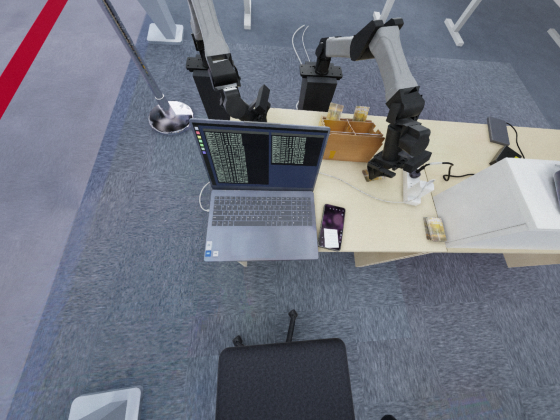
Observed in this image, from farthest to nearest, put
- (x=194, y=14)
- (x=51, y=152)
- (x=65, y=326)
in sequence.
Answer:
(x=51, y=152) → (x=65, y=326) → (x=194, y=14)

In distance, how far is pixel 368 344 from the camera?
3.773ft

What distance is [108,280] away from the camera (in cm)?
123.7

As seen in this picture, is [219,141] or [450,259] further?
[450,259]

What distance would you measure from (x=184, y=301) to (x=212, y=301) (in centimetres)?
16.8

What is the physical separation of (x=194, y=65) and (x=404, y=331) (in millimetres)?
1864

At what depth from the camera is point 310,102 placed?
3.258 feet

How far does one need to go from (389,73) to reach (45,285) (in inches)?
79.35

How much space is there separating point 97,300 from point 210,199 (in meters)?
0.888

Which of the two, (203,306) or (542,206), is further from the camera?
(203,306)

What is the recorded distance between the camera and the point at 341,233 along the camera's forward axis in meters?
0.636

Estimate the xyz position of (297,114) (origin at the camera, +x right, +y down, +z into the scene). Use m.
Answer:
(0.079, -0.404, 0.838)

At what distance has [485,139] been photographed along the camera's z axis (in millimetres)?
844

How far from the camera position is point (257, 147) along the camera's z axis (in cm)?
54.9

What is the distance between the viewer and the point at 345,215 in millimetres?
676

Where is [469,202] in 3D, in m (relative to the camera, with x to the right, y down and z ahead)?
(0.598, -0.020, 0.577)

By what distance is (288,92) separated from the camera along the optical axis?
6.288 ft

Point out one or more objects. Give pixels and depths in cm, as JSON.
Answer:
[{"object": "grey laptop", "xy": [251, 161], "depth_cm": 58.7}, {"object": "power bank", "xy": [499, 138], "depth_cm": 83.0}, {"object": "black phone", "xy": [328, 222], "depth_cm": 64.9}, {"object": "queue barrier post", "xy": [169, 112], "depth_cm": 163.3}]
